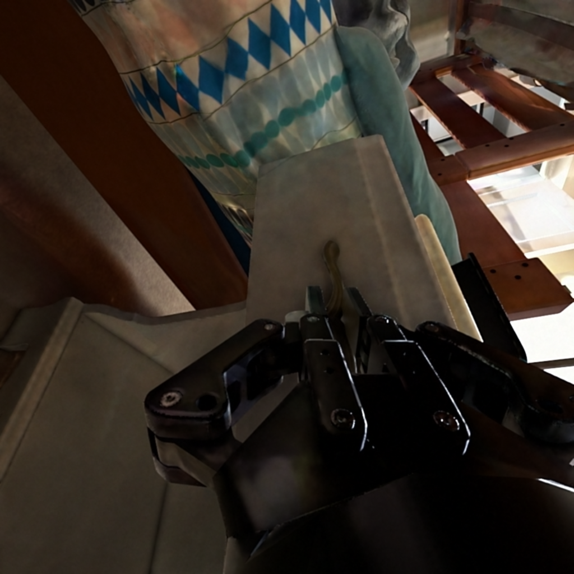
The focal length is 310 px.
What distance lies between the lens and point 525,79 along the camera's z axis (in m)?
1.209

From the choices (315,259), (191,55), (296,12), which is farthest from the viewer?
(296,12)

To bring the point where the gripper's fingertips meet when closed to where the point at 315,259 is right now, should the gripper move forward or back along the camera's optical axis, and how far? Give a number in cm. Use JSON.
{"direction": "forward", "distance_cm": 4.2}

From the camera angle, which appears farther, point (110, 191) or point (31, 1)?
point (110, 191)

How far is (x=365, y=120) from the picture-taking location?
0.399 metres

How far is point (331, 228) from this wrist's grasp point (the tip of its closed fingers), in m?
0.076

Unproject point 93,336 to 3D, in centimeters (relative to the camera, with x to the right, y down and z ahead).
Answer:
(-33.1, 8.5, 53.8)

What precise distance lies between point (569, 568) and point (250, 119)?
355 millimetres

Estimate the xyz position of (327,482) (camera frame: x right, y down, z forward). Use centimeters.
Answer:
(0.9, 4.2, 6.7)

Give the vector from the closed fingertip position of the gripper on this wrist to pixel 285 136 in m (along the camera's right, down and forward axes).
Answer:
(-0.025, -0.172, 0.165)

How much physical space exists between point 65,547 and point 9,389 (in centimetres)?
23.1

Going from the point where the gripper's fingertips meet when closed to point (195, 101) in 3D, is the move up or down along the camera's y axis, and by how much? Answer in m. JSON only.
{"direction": "up", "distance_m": 0.176}

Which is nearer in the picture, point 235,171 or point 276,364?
point 276,364

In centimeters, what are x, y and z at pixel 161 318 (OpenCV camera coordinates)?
(-22.7, 5.7, 56.6)

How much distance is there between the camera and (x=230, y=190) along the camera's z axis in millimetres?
365

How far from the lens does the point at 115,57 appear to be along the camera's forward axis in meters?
0.286

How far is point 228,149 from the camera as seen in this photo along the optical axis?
31.4cm

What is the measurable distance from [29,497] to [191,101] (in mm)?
512

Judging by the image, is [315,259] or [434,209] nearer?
[315,259]

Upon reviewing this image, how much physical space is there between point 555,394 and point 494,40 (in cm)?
175.2

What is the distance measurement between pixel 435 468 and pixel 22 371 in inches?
22.62

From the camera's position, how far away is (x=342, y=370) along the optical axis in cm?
9.2

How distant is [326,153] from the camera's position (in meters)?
0.292

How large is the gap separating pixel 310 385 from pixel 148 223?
489 millimetres

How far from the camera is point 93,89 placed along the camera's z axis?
36.6 cm

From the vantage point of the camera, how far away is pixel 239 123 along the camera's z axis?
0.318 metres

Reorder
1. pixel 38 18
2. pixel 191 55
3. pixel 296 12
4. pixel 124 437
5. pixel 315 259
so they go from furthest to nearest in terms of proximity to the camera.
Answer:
pixel 124 437
pixel 38 18
pixel 296 12
pixel 191 55
pixel 315 259
